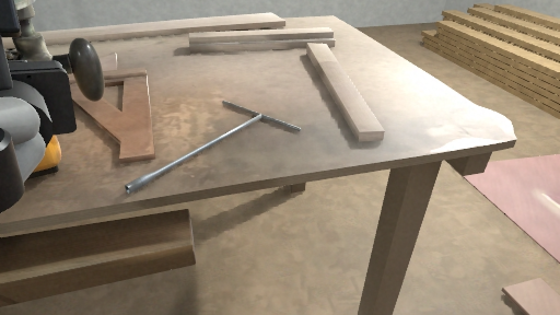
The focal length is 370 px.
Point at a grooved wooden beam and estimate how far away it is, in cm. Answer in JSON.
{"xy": [196, 46], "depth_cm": 102.5}
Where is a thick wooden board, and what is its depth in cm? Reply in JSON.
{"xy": [363, 115], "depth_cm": 70.4}
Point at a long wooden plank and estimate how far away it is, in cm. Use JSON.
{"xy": [114, 30], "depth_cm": 116.4}
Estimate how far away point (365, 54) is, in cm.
107.1
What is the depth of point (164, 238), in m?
0.532
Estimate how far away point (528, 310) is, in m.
1.219
